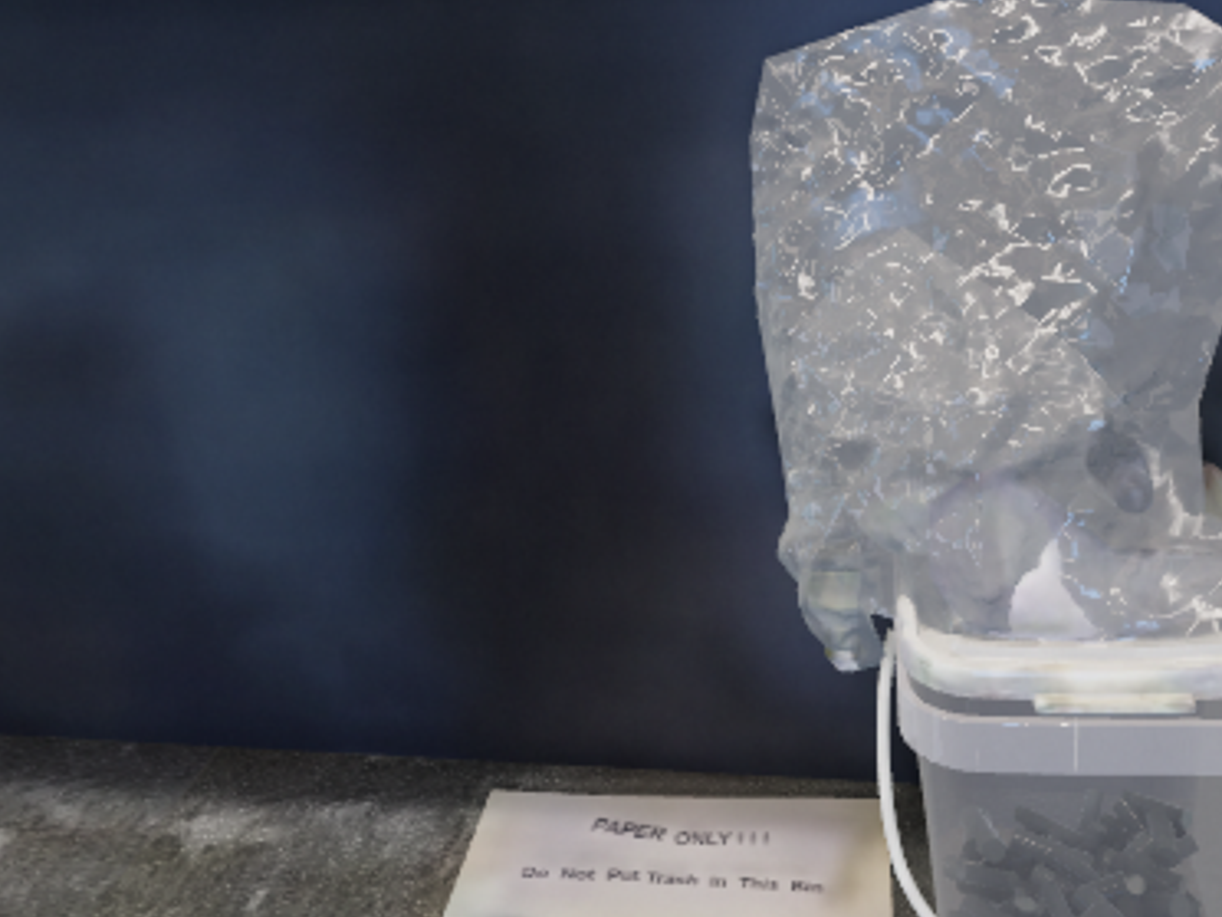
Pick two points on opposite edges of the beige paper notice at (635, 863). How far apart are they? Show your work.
Real size ≈ 26.8 cm
Opposite edges: (467, 859), (889, 870)
Size in the image = sqrt((889 - 467)^2 + (870 - 859)^2) = 422 px
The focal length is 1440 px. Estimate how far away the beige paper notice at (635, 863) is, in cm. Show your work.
Depth = focal length * real size / size in the image = 1440 * 26.8 / 422 = 91.5 cm
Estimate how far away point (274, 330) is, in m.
0.945
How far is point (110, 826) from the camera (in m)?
0.978
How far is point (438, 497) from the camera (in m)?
0.962
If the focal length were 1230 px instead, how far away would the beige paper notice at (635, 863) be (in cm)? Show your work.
Depth = focal length * real size / size in the image = 1230 * 26.8 / 422 = 78.1 cm
